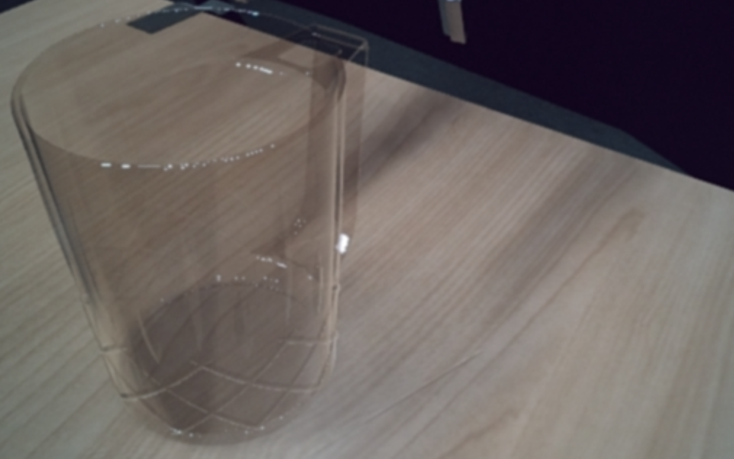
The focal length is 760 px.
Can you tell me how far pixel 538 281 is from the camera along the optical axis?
27.3cm

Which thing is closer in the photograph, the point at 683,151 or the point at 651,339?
the point at 651,339

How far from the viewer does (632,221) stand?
30.0cm

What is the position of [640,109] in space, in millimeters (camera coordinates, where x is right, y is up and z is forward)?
(515, 226, 1440)

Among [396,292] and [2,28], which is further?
[2,28]

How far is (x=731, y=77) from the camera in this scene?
49.11 inches

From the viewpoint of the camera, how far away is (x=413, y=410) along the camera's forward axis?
0.229 metres

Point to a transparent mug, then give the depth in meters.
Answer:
[173,112], 0.226 meters

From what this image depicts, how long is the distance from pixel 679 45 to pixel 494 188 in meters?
1.167

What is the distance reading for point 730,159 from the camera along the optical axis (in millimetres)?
1300

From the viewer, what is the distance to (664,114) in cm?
139.0

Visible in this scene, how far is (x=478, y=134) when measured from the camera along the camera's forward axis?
346 millimetres

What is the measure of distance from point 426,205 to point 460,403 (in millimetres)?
97

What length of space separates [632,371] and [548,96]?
54.70 inches

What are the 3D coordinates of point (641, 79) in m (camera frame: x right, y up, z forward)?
(0.510, 0.279, 1.418)

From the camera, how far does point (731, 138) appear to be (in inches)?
50.65

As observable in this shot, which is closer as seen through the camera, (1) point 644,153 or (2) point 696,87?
(2) point 696,87

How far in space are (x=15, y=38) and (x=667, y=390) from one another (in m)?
0.367
